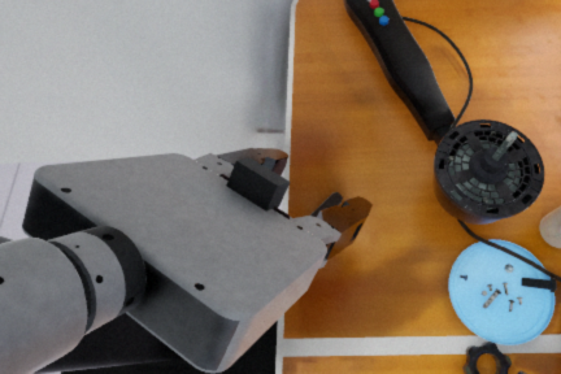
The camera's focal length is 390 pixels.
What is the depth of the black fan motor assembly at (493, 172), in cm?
45.3
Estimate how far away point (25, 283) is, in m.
0.145
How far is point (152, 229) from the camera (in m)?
0.218
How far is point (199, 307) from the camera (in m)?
0.190
